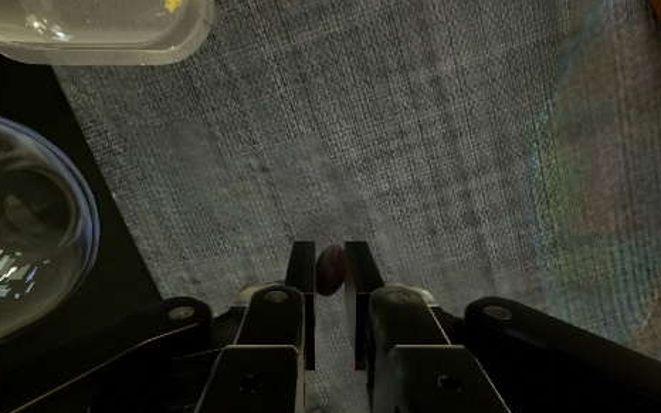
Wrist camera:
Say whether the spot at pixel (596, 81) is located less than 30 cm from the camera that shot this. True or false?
True
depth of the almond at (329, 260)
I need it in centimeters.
11.5
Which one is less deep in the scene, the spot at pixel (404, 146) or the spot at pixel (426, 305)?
spot at pixel (426, 305)
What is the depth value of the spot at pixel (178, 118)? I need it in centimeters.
15.9
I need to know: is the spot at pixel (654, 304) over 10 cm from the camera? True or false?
True
